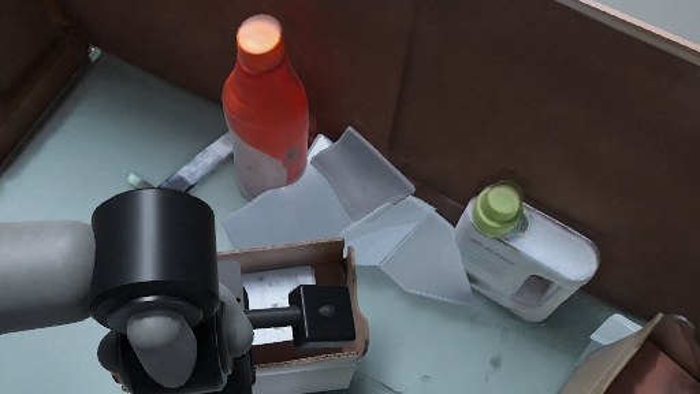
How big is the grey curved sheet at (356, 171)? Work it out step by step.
True span: about 9.2 cm
Endpoints: (333, 143), (384, 204)
Apparent span = sqrt((384 - 333)^2 + (204 - 143)^2) = 80 px
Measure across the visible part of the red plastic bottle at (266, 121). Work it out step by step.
True span: about 8.7 cm
Endpoints: (229, 129), (307, 114)
Apparent span = sqrt((307 - 229)^2 + (129 - 114)^2) = 79 px
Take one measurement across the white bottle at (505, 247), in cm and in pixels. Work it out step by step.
True span: about 13.7 cm
Endpoints: (459, 220), (575, 290)
Apparent span = sqrt((575 - 459)^2 + (290 - 220)^2) = 135 px
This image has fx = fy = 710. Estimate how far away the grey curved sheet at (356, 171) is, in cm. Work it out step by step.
Distance from the camera = focal length * true span / apparent span = 710 * 9.2 / 80 = 81.6 cm
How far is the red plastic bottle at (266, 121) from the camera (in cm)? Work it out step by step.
Distance from the camera = focal length * true span / apparent span = 710 * 8.7 / 79 = 78.2 cm
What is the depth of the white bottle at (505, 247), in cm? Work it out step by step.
Distance from the camera = focal length * true span / apparent span = 710 * 13.7 / 135 = 72.1 cm
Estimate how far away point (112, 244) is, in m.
0.343
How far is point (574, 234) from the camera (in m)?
0.730
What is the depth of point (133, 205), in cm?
35.0
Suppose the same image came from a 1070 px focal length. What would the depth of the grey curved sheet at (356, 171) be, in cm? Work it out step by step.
Distance from the camera = focal length * true span / apparent span = 1070 * 9.2 / 80 = 123.0 cm
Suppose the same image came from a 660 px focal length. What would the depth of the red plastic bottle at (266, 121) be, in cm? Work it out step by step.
Distance from the camera = focal length * true span / apparent span = 660 * 8.7 / 79 = 72.7 cm
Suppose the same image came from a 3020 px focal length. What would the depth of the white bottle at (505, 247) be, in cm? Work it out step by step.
Distance from the camera = focal length * true span / apparent span = 3020 * 13.7 / 135 = 306.5 cm
